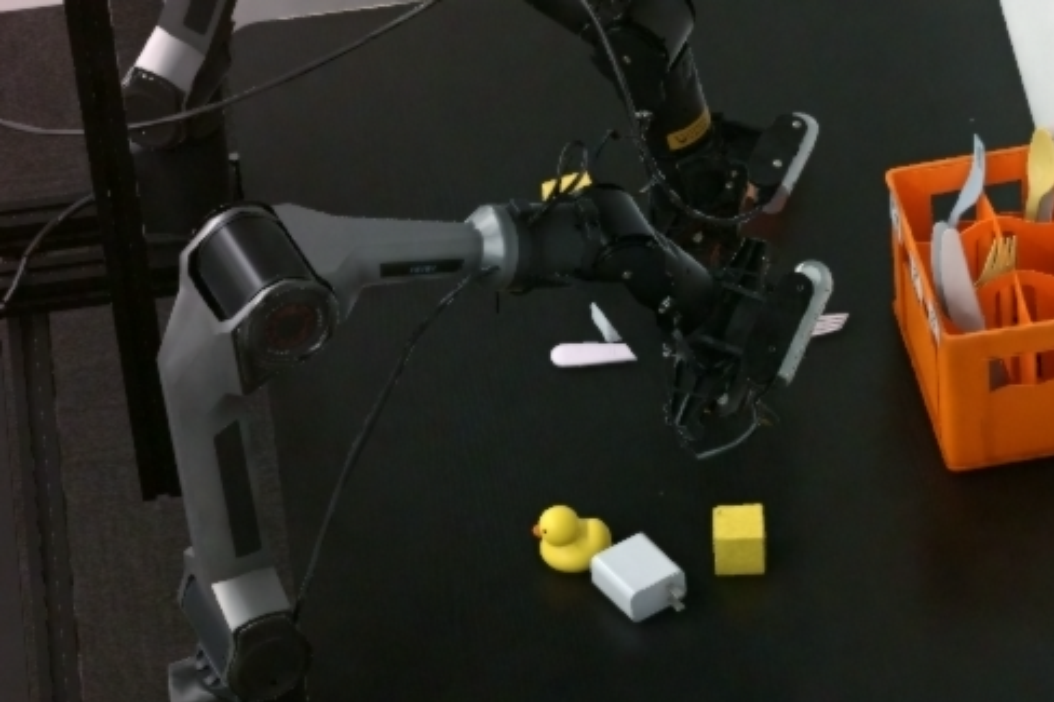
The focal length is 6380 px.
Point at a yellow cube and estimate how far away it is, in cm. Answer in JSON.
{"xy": [748, 545], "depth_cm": 445.4}
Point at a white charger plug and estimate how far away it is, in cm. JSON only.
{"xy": [661, 586], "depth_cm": 443.5}
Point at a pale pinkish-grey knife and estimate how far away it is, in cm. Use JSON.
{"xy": [962, 318], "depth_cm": 451.1}
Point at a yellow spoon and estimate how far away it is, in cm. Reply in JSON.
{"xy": [1042, 171], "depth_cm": 460.3}
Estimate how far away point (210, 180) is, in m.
4.752
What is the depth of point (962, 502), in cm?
451.9
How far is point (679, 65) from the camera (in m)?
4.520
